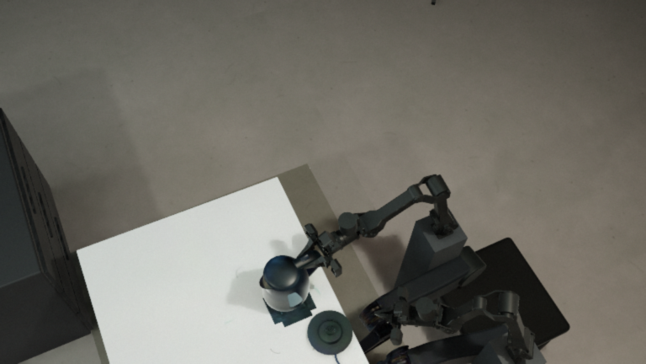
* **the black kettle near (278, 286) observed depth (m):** 2.05
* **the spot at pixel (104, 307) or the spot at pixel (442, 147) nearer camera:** spot at pixel (104, 307)
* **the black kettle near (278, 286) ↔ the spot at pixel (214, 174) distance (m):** 1.48
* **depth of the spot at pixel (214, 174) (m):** 3.42
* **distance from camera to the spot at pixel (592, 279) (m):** 3.19
